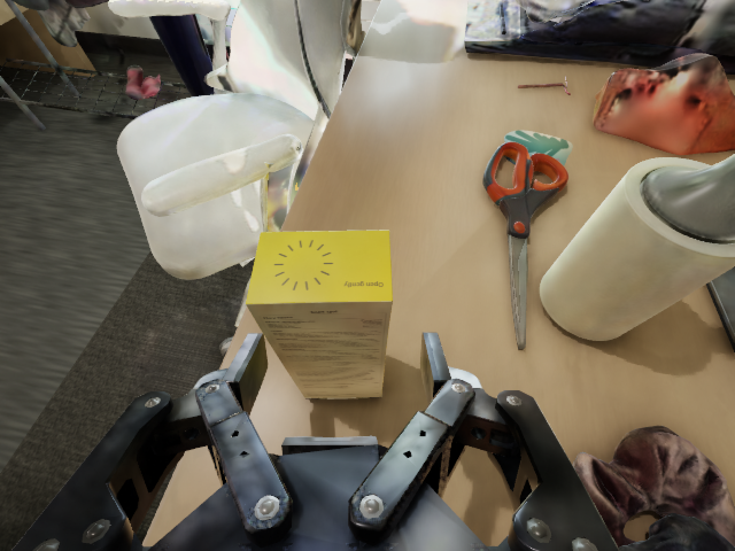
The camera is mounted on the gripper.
Question: The gripper must shift which way to line up with the red-orange wrapper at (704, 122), left or right? Tell me briefly.
Answer: It's right for the red-orange wrapper.

Question: I need to point straight at the white lint roller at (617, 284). How much left/right, how much up/down? Round it. Tell me briefly.
Answer: Shift it 15 centimetres to the right and 2 centimetres up.

Question: Determine which is closer to the fingertips between the surface at (562, 181) and the surface at (621, 204). Tell me briefly.
Answer: The surface at (621, 204) is nearest.

